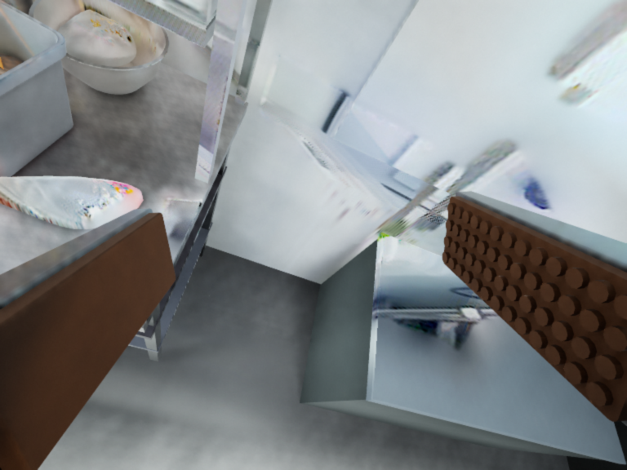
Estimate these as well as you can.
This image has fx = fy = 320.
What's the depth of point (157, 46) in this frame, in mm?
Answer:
686 mm
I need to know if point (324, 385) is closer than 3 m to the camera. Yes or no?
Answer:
yes
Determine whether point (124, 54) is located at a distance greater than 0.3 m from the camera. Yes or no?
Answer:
yes
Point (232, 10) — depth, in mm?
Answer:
376 mm
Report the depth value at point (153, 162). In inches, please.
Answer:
25 in
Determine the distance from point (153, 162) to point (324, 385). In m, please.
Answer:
1.00 m
